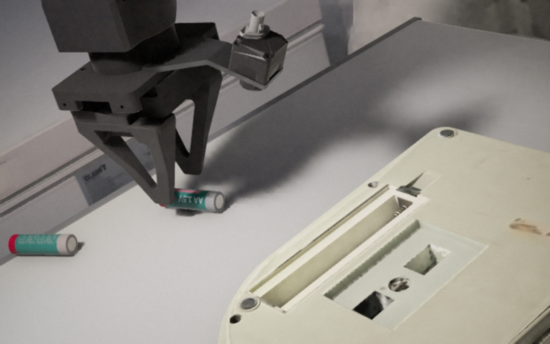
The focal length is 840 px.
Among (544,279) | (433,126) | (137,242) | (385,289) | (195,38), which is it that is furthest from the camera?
(433,126)

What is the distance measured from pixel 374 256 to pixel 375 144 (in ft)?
0.60

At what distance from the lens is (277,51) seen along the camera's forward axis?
1.579 feet

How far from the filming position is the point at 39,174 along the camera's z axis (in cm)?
81.4

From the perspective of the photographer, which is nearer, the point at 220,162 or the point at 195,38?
the point at 195,38

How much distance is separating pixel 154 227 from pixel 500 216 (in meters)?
0.25

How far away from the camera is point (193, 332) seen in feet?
1.56

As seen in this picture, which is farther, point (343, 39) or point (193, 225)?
point (343, 39)

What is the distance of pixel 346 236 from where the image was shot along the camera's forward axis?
466 mm

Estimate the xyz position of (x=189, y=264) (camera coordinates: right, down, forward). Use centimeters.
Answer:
(-5.4, 5.9, 53.6)

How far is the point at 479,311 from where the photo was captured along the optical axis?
383 mm

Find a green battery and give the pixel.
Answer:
[193, 200]

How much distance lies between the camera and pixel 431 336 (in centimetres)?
37.6

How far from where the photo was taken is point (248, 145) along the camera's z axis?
2.150 feet

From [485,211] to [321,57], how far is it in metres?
0.59

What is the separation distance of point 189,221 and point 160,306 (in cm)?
8.8

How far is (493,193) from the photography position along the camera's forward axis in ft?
1.50

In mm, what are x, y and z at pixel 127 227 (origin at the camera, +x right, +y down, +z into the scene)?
(-104, 39, 593)
